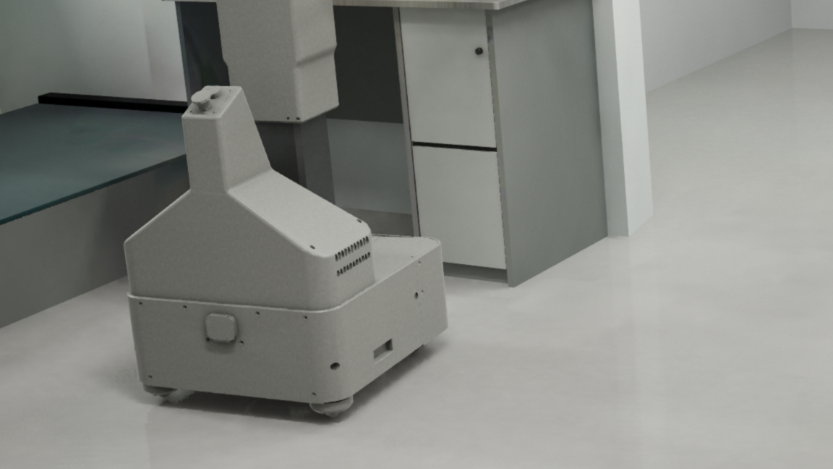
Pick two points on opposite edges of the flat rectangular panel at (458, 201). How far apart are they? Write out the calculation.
Physical size ≈ 28.2 cm
Edge pixels: (454, 148), (464, 264)
Apparent size = √((464 - 454)² + (264 - 148)²) = 116 px
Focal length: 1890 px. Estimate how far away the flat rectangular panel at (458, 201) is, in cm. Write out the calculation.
Distance = focal length · physical size / apparent size = 1890 · 28.2 / 116 = 459.5 cm
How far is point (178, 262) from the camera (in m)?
3.731
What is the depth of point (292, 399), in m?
3.687
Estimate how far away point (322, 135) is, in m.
3.903
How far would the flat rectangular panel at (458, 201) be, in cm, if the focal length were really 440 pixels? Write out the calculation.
Distance = focal length · physical size / apparent size = 440 · 28.2 / 116 = 107.0 cm
